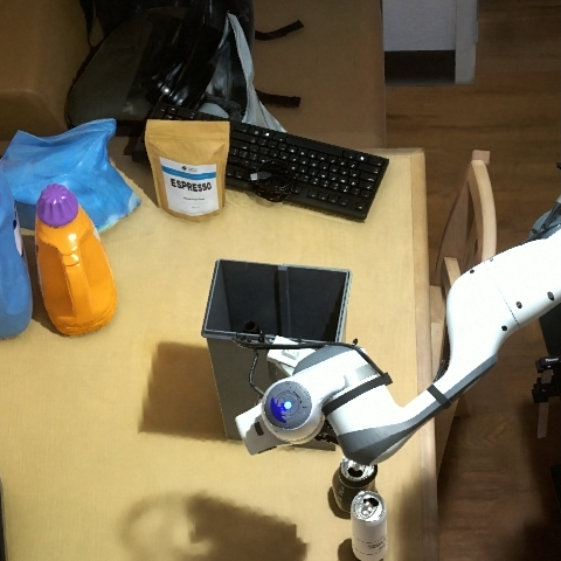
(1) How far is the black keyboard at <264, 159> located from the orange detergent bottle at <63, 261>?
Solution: 1.6ft
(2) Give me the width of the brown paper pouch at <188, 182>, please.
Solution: 0.4ft
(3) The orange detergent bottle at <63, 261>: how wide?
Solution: 0.4ft
